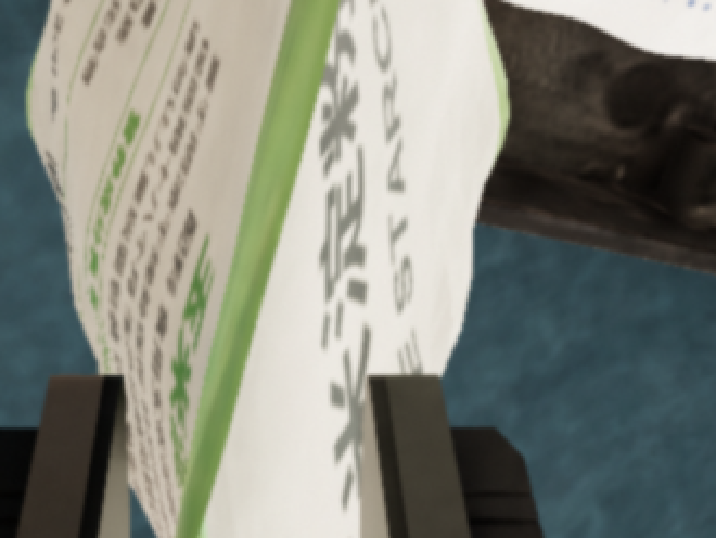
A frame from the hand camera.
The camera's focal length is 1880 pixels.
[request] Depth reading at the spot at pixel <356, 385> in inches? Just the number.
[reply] 8.4
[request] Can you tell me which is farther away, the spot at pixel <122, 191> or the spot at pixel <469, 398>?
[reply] spot at pixel <469, 398>
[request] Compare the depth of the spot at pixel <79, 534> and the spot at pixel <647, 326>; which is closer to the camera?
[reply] spot at pixel <79, 534>
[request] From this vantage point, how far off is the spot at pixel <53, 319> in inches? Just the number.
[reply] 16.6
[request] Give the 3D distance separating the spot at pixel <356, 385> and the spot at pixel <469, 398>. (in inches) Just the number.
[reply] 10.1
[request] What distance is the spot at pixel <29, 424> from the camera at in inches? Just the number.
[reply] 16.9
